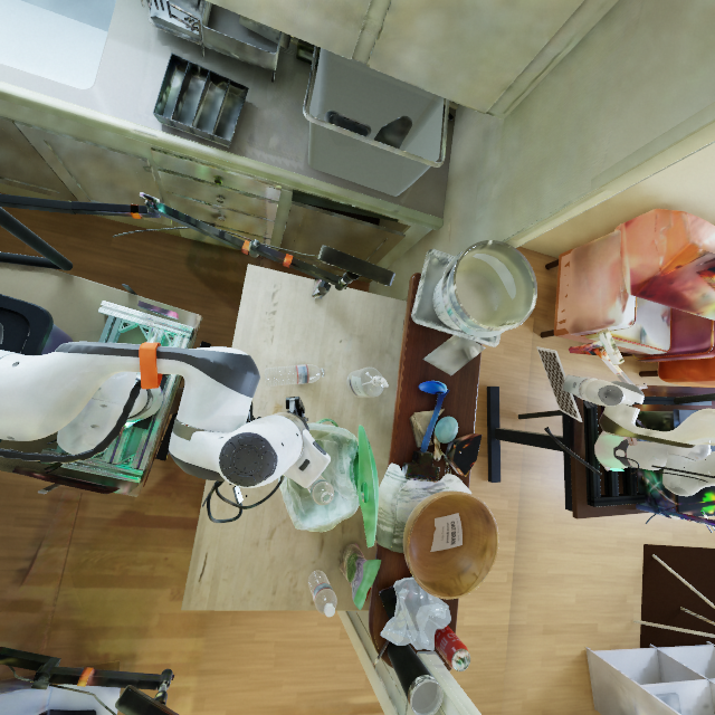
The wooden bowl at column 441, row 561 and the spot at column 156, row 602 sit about 1521mm from each other.
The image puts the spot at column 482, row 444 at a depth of 2454mm.
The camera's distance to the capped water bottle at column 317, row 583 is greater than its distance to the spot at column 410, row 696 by 197mm.
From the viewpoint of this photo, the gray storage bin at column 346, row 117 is 1244mm away.
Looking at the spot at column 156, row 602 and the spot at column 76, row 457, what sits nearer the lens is the spot at column 76, row 457.
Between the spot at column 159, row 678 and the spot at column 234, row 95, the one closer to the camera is the spot at column 159, row 678.
